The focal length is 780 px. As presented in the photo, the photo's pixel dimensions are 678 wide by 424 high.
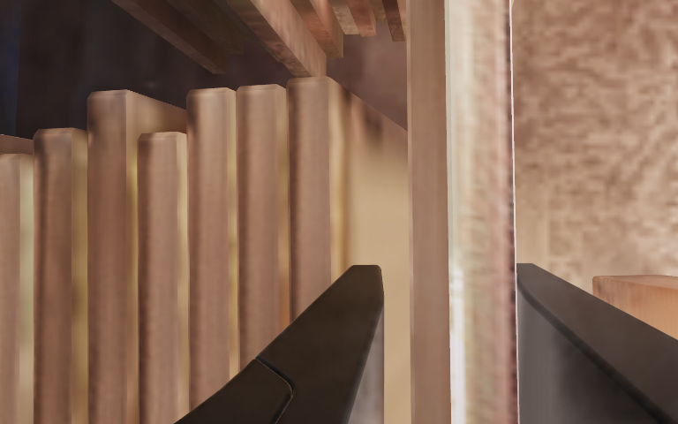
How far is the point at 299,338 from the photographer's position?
0.259ft

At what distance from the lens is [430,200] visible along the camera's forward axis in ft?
0.317

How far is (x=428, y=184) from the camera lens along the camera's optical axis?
0.318ft

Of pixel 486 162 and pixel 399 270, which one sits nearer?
pixel 486 162

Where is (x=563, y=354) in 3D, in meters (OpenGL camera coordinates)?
(0.023, -0.015, -0.081)

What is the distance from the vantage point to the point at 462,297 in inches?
3.39

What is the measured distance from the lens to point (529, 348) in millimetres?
91

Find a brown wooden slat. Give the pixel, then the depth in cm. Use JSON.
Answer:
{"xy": [203, 179], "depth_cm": 12.3}

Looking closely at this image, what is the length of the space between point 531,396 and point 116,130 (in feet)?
0.239

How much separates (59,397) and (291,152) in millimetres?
52

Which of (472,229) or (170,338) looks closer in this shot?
(472,229)

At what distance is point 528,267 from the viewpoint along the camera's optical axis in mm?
102

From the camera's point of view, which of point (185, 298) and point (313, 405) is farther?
point (185, 298)

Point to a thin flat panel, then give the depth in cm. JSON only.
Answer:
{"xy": [492, 394], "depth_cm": 8.5}

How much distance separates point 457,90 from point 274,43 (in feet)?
0.620

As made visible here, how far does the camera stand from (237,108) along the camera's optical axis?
0.124m

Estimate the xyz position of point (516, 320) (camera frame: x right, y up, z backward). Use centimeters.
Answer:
(1.9, -1.2, -8.5)

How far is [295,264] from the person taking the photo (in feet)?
0.405

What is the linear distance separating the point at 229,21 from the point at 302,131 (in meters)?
0.218
